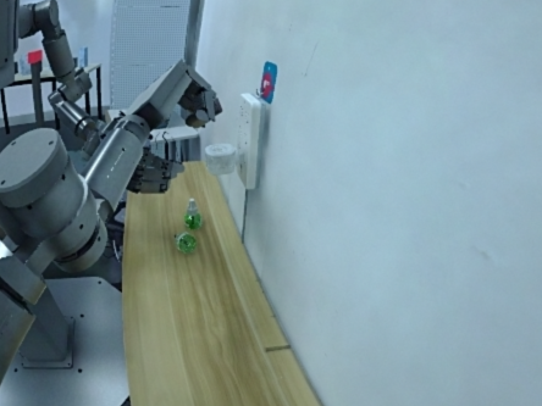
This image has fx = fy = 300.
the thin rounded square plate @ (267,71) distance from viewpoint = 532 mm
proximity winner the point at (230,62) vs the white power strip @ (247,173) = the white power strip @ (247,173)
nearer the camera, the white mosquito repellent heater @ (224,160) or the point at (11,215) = the point at (11,215)
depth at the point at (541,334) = 125 mm
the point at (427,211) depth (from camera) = 222 mm
